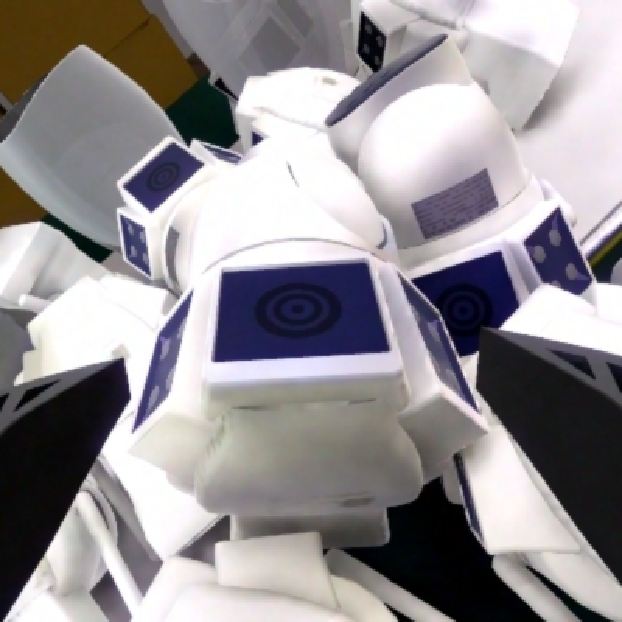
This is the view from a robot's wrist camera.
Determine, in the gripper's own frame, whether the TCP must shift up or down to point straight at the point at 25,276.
down

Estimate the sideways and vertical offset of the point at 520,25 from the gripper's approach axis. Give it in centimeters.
right by 17.7 centimeters, then up by 10.8 centimeters

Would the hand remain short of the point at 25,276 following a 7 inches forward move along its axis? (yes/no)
yes

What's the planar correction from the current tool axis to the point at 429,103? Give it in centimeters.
right by 6.1 centimeters, then up by 5.5 centimeters

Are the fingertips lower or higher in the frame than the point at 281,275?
lower

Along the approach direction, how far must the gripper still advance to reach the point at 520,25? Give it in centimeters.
approx. 35.3 centimeters

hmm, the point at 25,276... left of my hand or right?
left

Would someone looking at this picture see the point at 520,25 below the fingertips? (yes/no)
no

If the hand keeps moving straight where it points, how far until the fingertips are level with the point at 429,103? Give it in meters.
approx. 0.143 meters

